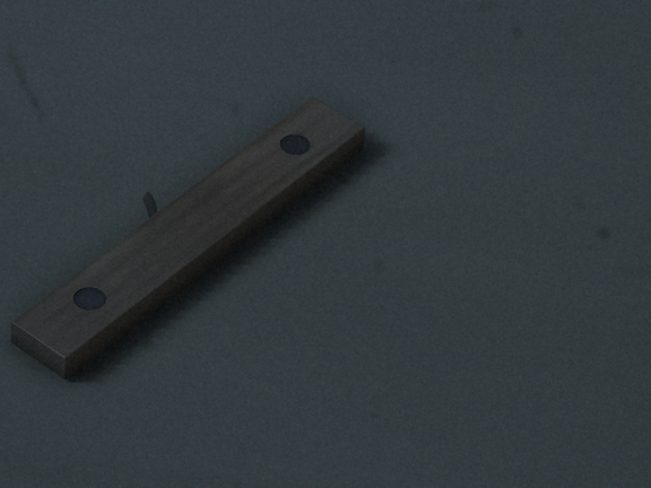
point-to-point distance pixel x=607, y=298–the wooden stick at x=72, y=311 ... 12.8 centimeters.
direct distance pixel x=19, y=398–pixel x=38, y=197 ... 6.7 centimeters.
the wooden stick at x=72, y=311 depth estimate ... 61.7 centimeters.
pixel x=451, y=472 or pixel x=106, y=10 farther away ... Pixel x=106, y=10.
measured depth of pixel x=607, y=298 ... 64.3 centimeters.
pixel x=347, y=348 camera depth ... 62.5 centimeters.
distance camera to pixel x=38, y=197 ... 65.5 centimeters.
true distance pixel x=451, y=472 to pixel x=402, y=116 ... 12.1 centimeters.
